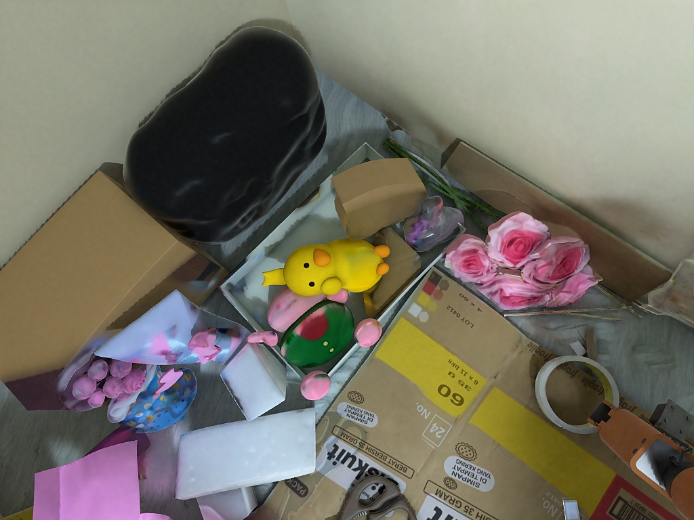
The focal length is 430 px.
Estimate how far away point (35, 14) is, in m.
0.403
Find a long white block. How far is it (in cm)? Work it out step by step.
Position in the image: (263, 444)
Edge pixels: (176, 467), (315, 439)
Apparent size = √((315 - 176)² + (467 - 439)²) = 142 px
True size ≈ 16.7 cm
Depth = focal length × true size / apparent size = 430 × 16.7 / 142 = 50.6 cm
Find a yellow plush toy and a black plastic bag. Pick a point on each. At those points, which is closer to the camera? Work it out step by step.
Yellow plush toy: at (335, 267), depth ≈ 56.7 cm
Black plastic bag: at (199, 181), depth ≈ 50.4 cm
Compare the depths: 50.4 < 56.7
Closer to the camera: black plastic bag
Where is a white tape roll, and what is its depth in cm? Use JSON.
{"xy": [609, 390], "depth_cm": 54.8}
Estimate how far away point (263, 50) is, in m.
0.519
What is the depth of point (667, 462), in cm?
35.6
